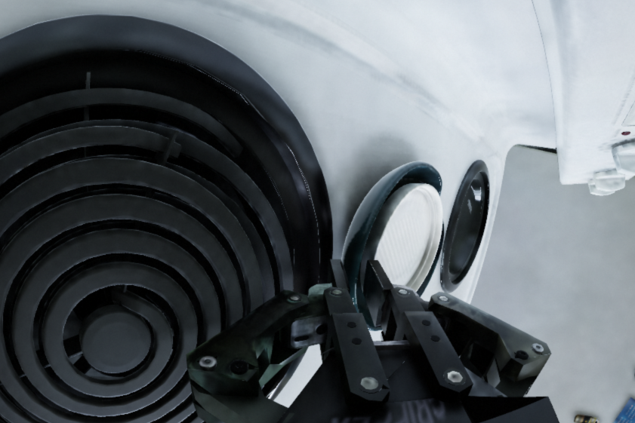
What's the approach-axis offset to pixel (363,193) from the fingertips? In inches, please.
Approx. 1.4 inches.

In this wrist-cam shot, is pixel (406,166) right of the fingers? Return a boolean.
True

sideways move needed to align with pixel (363,193)? In inches, please.
0.4 inches to the right.

how far away is pixel (359,120) from the camera in this shot
In inches, please.
Approx. 6.6 inches.

Need the left-right offset of pixel (359,120) wrt the fingertips. In inches, please.
0.2 inches to the right.

By how much should the gripper move forward to bring its tips level with pixel (406,166)? In inches, please.
Approx. 0.9 inches.

